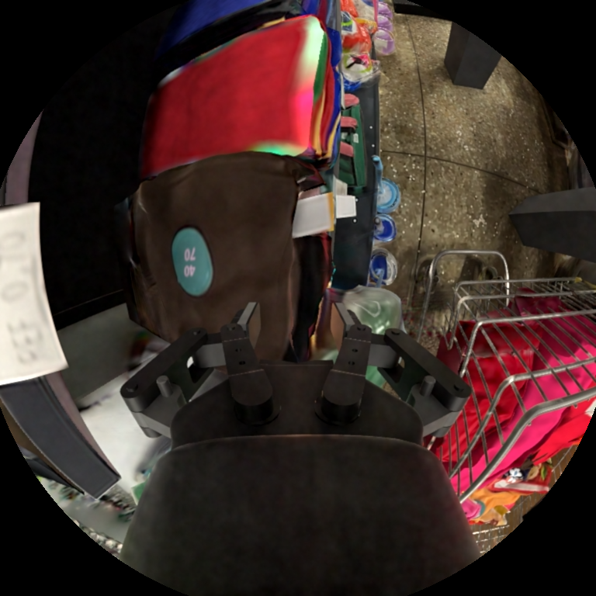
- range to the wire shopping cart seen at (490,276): 54 centimetres
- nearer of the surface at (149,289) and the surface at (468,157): the surface at (149,289)
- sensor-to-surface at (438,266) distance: 69 centimetres
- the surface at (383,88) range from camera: 53 centimetres
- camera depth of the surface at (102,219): 29 centimetres
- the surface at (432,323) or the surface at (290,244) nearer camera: the surface at (290,244)
